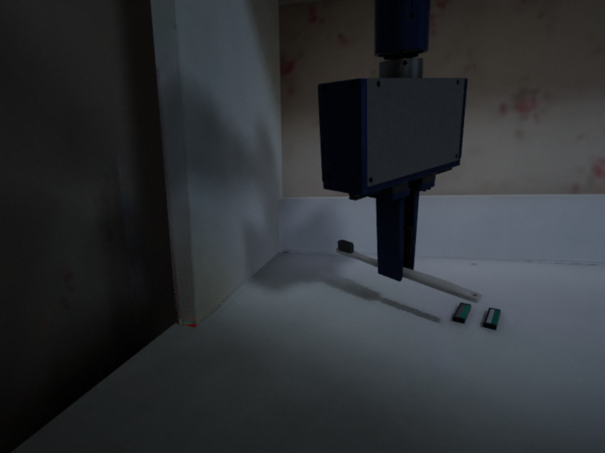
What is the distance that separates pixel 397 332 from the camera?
31.5 cm

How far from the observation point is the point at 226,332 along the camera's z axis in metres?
0.324

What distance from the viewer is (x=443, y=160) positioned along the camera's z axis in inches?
12.99

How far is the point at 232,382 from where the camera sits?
9.92 inches

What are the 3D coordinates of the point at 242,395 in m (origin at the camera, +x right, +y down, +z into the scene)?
(-0.041, 0.116, 0.239)

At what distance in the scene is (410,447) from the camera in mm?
193

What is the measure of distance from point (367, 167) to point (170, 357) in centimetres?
22.1

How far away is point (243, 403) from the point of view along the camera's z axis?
0.758 ft

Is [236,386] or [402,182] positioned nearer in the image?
[236,386]

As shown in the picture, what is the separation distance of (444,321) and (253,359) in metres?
0.185

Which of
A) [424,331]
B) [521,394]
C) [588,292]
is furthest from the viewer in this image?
[588,292]

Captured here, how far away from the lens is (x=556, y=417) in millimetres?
211

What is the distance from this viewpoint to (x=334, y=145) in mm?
270

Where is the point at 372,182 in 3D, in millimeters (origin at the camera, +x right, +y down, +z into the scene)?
(54, -34, 266)

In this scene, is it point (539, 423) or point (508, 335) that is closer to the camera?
point (539, 423)

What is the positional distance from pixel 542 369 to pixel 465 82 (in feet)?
0.829

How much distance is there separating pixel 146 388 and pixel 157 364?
30 millimetres
